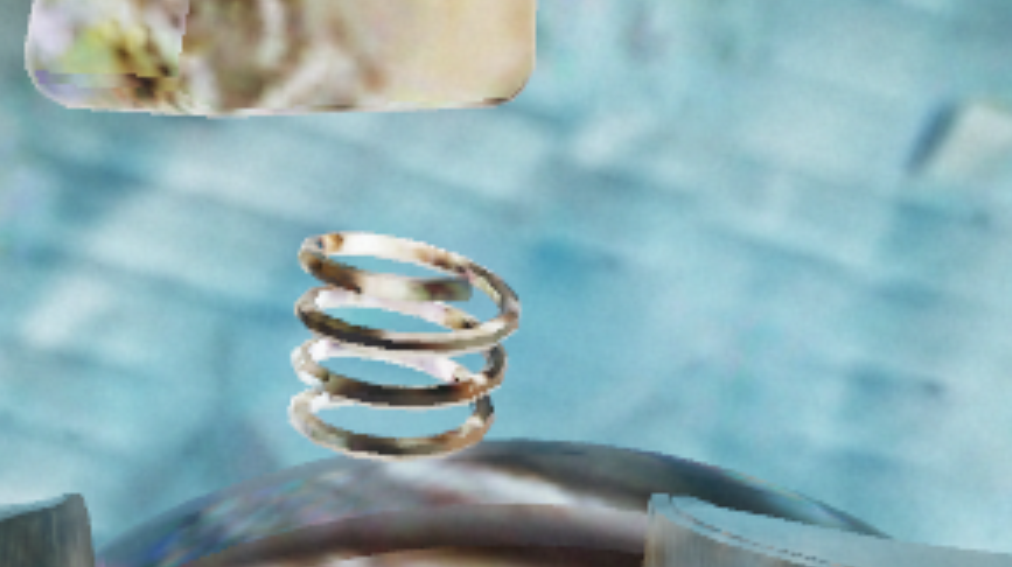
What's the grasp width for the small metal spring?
1.9 cm.
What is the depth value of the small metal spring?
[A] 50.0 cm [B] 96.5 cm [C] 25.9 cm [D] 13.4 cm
D
